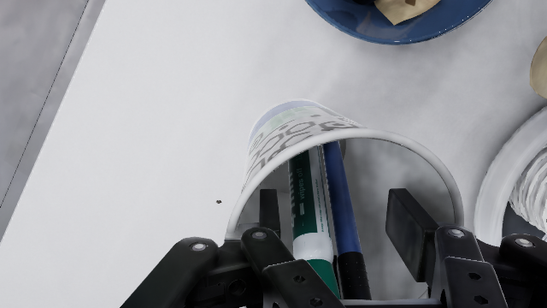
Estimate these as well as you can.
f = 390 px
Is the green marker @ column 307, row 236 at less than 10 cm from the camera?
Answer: No
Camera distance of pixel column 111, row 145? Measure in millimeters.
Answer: About 330 mm.
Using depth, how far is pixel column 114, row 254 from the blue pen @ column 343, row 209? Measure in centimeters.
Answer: I'd say 26.5 cm.
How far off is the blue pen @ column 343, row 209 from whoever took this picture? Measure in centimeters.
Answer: It's roughly 18.4 cm from the lens.
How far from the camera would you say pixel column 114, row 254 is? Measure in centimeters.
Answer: Somewhere near 36.6 cm.
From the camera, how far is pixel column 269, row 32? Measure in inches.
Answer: Maybe 12.4 in.
